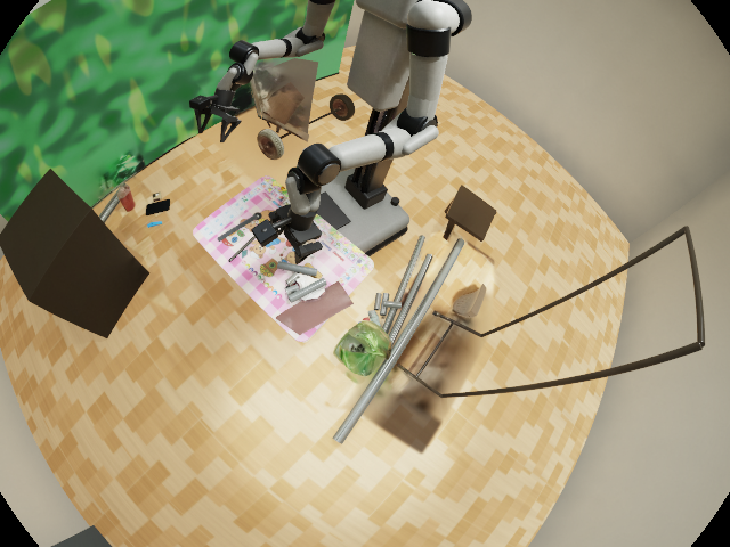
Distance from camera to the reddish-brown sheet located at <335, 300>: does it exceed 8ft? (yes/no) no
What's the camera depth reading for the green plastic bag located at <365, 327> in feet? approx. 3.8ft
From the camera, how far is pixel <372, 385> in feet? approx. 3.8ft
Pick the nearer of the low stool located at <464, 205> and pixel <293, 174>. pixel <293, 174>
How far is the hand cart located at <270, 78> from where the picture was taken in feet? approx. 5.0ft
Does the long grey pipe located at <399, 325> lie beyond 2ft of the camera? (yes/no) yes
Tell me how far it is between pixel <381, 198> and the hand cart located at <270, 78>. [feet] approx. 3.7ft
